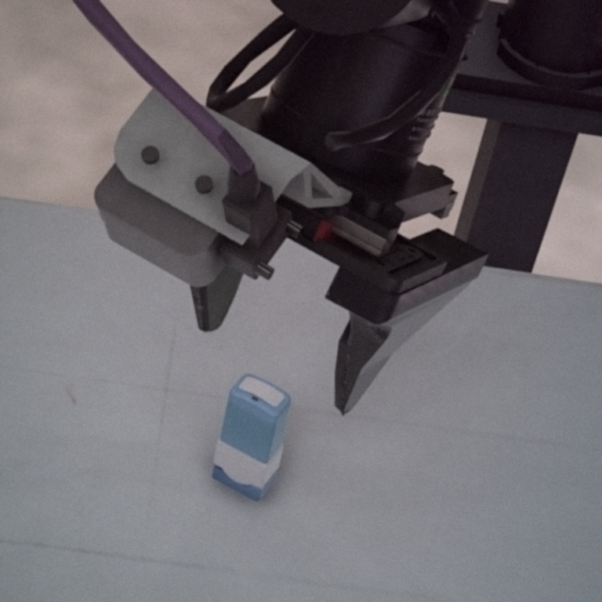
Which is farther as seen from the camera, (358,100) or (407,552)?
(407,552)

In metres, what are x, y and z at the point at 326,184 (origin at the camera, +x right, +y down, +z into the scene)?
(0.008, -0.037, 0.583)

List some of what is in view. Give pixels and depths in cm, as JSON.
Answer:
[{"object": "blue white block", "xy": [244, 488], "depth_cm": 75.9}]

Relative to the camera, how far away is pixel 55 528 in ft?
2.418

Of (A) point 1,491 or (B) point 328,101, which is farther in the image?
(A) point 1,491

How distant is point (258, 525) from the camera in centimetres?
75.4

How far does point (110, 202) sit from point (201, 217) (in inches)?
1.19

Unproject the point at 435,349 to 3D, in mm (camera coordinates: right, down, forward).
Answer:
(61, 22, 841)

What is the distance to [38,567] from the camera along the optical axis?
28.44 inches

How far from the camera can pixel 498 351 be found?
0.846 meters

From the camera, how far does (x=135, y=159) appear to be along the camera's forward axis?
56.8 centimetres

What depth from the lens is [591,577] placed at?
0.761 metres

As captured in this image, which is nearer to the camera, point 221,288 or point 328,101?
point 328,101

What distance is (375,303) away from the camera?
598 mm

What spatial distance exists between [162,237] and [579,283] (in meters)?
0.372

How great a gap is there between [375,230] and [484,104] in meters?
0.368

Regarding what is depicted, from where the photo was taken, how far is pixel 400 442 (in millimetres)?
798
